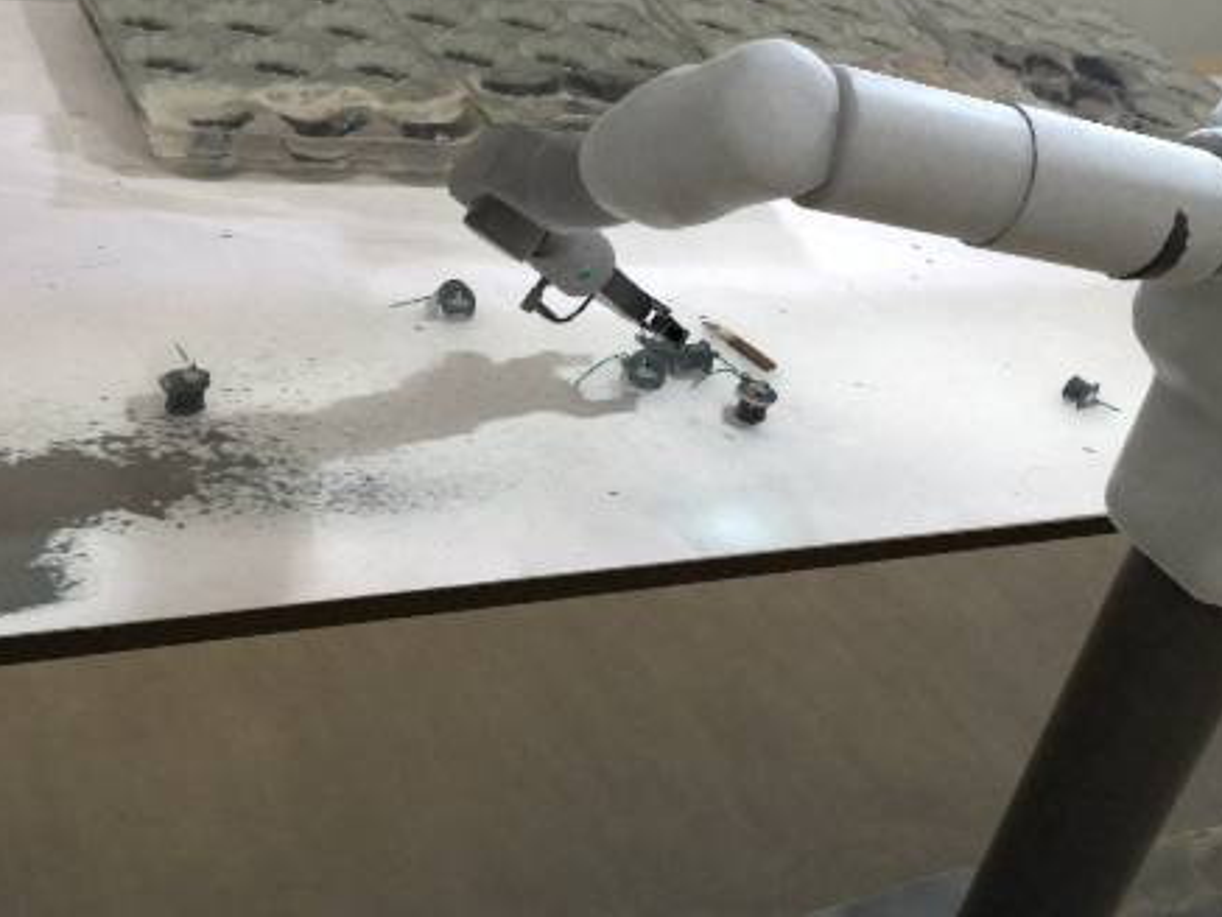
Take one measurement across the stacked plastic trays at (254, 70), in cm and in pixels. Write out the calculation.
Real span ~ 37.6 cm
Endpoints: (103, 61), (452, 83)
Span in the image = sqrt((452 - 103)**2 + (83 - 61)**2) = 350 px
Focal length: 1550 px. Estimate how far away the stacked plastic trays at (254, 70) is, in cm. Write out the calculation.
Distance from the camera = focal length * real span / span in the image = 1550 * 37.6 / 350 = 166.5 cm
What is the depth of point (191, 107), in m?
1.622
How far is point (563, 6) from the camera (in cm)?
210.3
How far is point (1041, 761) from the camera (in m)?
1.377
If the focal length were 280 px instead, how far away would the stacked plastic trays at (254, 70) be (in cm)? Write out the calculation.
Distance from the camera = focal length * real span / span in the image = 280 * 37.6 / 350 = 30.1 cm
